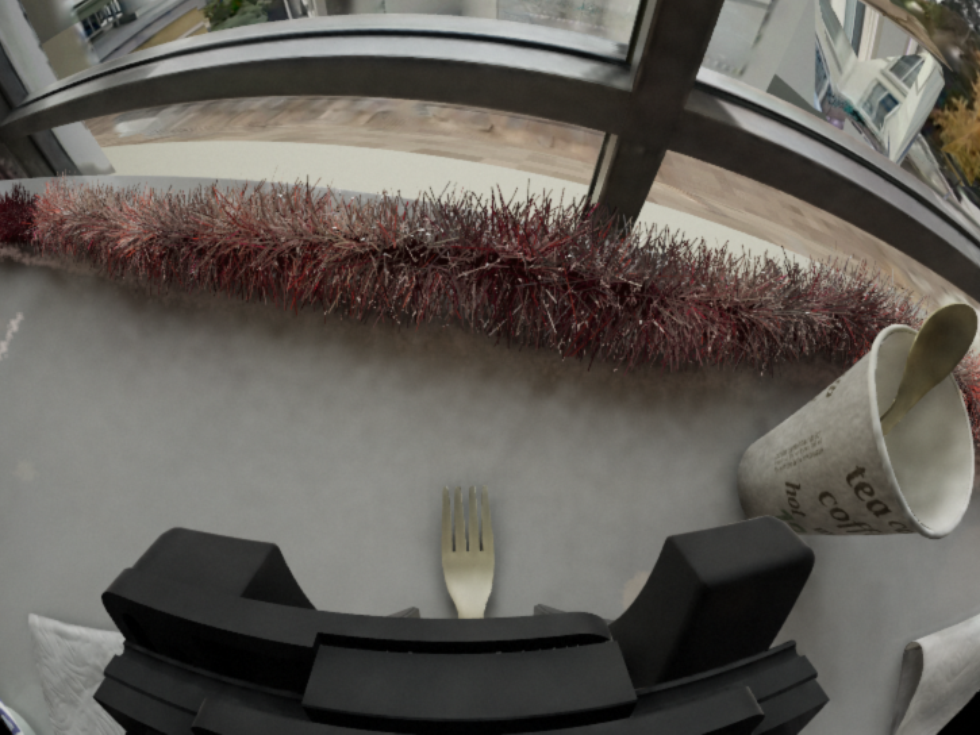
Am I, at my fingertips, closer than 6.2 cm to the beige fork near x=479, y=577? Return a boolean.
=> True
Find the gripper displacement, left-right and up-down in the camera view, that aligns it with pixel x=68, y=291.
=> In the wrist camera view, aligning the jaws with pixel x=68, y=291 takes a move of 36.2 cm to the left and 11.9 cm up.
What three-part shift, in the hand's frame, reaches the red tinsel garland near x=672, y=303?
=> The move that takes the tool tip to the red tinsel garland, in its own frame, is 10.8 cm to the right, 10.1 cm up and 10.2 cm forward.
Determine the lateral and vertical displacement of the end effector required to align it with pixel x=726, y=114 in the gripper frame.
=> The alignment correction needed for pixel x=726, y=114 in the end effector's frame is 20.8 cm to the right and 24.9 cm up.
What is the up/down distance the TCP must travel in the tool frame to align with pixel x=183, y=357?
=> In the gripper's frame, pixel x=183, y=357 sits relative to its pointing line, up or down, at 7.0 cm up.
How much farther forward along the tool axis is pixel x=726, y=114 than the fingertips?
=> The remaining forward travel before the fingers are even with pixel x=726, y=114 is 19.4 cm.
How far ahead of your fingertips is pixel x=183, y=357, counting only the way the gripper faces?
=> To be level with pixel x=183, y=357, the gripper must still advance 11.4 cm.
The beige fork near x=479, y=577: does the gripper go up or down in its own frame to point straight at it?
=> For pointing at the beige fork near x=479, y=577, the required vertical shift in the gripper's own frame is down.
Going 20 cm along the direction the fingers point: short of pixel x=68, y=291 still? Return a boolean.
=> False
